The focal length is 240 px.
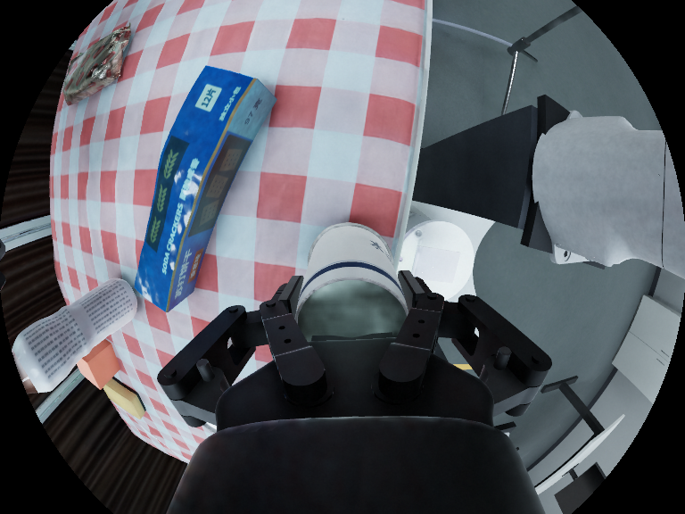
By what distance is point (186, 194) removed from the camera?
141mm

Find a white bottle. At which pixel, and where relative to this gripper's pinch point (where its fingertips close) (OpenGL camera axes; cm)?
[84,330], offset (-27.0, -5.5, 2.4)

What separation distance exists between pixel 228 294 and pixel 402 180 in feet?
0.64

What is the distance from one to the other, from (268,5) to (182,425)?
0.66 m

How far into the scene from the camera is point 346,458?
0.065 ft

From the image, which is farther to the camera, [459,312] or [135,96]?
[135,96]

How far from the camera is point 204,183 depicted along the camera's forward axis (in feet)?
0.47

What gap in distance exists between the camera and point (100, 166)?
0.17 m

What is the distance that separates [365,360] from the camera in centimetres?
7.2

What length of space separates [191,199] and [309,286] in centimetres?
11.7

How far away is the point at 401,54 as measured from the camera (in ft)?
0.50

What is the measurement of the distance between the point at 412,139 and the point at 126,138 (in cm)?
31.2

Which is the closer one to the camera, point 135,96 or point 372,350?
point 372,350

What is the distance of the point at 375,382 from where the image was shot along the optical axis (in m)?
0.06

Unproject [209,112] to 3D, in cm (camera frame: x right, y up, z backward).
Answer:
(-9.3, 10.1, -12.6)

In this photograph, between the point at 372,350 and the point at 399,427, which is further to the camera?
the point at 372,350

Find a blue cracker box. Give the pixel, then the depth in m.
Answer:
(199, 157), 0.134 m

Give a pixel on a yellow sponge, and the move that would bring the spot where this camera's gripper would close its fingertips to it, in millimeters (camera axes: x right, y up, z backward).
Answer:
(113, 385), offset (-473, -243, -115)

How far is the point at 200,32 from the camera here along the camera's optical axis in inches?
5.37

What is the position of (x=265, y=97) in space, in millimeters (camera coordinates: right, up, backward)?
(-59, 123, -147)
